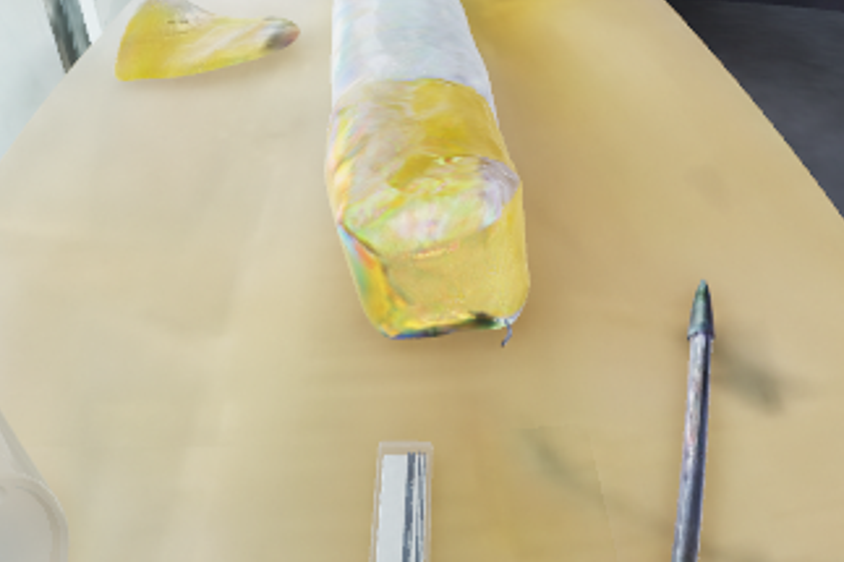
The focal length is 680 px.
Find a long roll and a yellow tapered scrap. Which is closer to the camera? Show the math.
Long roll: pixel (427, 184), depth ≈ 20.2 cm
Yellow tapered scrap: pixel (189, 30), depth ≈ 40.3 cm
Depths: 20.2 < 40.3
Closer to the camera: long roll
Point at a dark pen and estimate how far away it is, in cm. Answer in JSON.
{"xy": [701, 343], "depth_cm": 22.5}
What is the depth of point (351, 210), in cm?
20.1
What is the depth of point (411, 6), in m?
0.314
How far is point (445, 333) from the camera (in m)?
0.236
